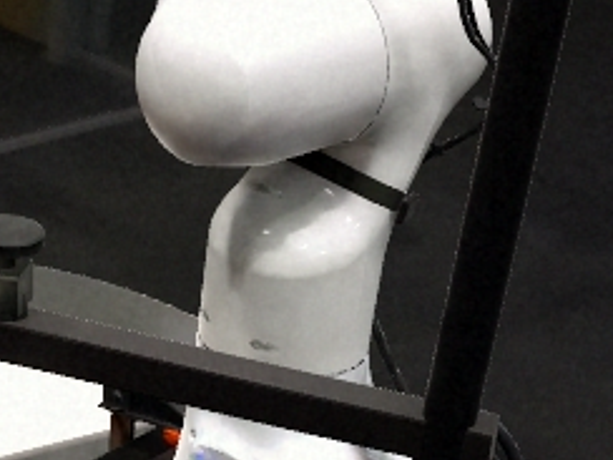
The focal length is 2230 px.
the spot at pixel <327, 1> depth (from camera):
4.3 feet.
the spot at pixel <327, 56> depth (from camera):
4.2 feet.
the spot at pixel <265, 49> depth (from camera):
4.1 feet.
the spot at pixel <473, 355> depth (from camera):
3.4 feet.
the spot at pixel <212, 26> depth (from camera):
4.1 feet.
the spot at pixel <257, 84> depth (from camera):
4.1 feet.
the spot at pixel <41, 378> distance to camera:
6.3 feet.
